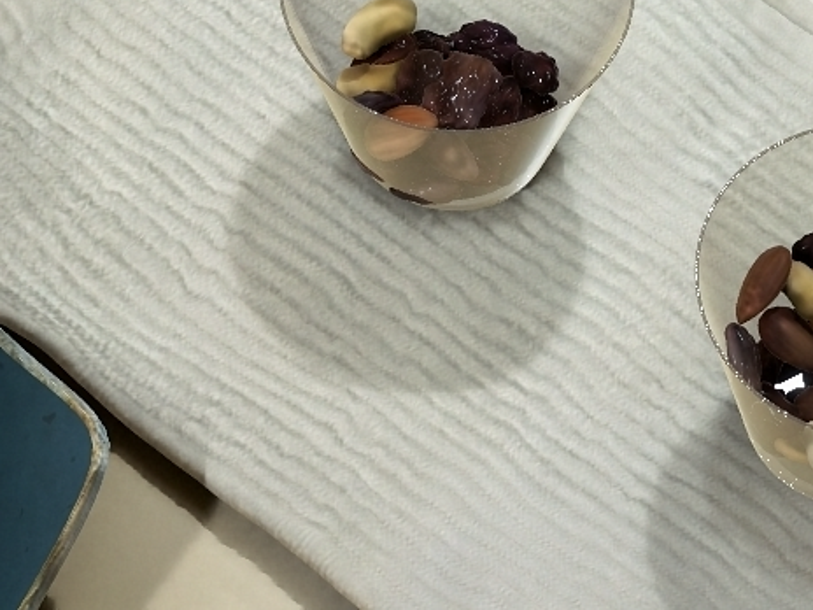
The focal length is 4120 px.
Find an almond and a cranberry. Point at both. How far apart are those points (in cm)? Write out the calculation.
Almond: at (770, 269), depth ≈ 101.8 cm
Cranberry: at (470, 86), depth ≈ 106.4 cm
Difference in the image plane ≈ 8.9 cm
Depth difference = 106.4 - 101.8 = 4.6 cm
Straight-line distance = √(difference in the image plane² + depth difference²) = √(8.9² + 4.6²) = 10.0 cm
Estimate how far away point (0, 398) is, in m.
1.005
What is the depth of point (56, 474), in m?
0.982
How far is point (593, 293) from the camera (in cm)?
106.3
